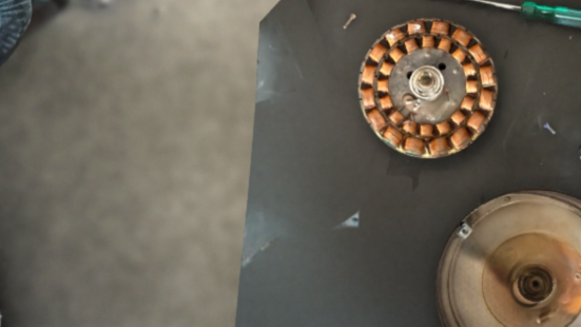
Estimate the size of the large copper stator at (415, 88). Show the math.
Physical size ≈ 14.6 cm
Edges: (357, 88), (497, 88)
Apparent size = 497 − 357 = 140 px
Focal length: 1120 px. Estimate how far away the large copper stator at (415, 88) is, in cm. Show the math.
Distance from the camera = focal length × physical size / apparent size = 1120 × 14.6 / 140 = 116.8 cm
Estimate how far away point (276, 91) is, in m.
1.22
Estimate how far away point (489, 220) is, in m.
1.16
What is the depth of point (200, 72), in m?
1.97
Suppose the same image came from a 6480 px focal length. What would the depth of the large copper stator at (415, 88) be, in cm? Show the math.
Distance from the camera = focal length × physical size / apparent size = 6480 × 14.6 / 140 = 675.8 cm
